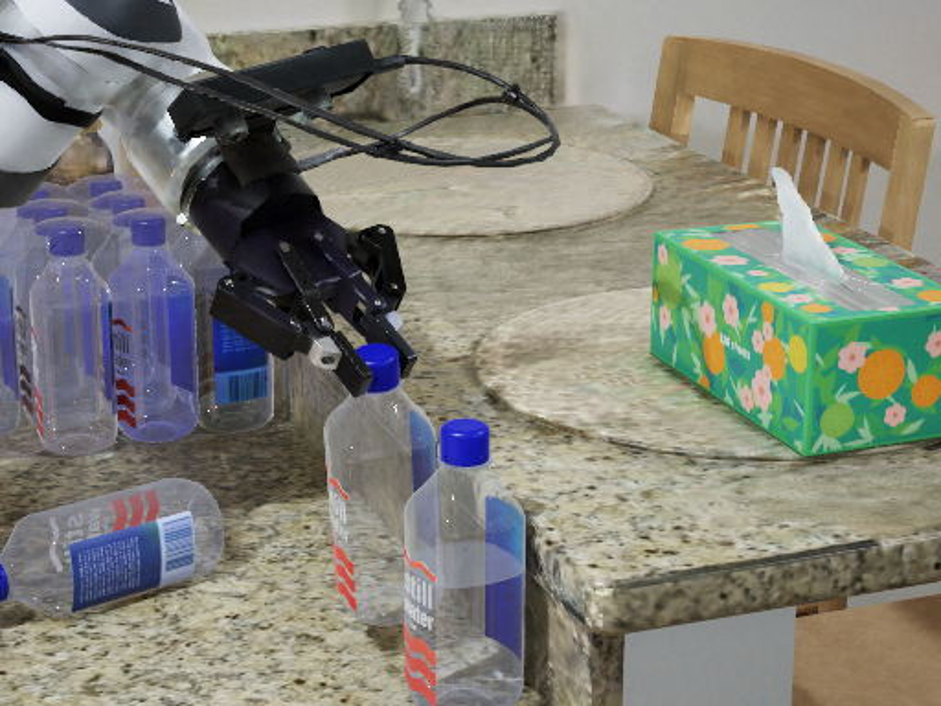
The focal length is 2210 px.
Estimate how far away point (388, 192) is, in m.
2.05
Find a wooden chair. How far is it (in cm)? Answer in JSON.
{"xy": [813, 85], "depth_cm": 217.2}
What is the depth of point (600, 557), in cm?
126.7
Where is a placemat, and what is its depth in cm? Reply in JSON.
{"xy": [579, 359], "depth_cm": 158.8}
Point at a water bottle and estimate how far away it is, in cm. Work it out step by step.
Location: (94, 563)
Endpoints: (7, 576), (222, 518)
Apparent size = sqrt((222 - 7)^2 + (576 - 518)^2) = 223 px
Real size: about 15.4 cm
Distance from the camera = focal length * real size / apparent size = 2210 * 15.4 / 223 = 152.6 cm
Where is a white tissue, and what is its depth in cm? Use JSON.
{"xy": [798, 228], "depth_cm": 149.1}
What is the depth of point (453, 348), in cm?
163.2
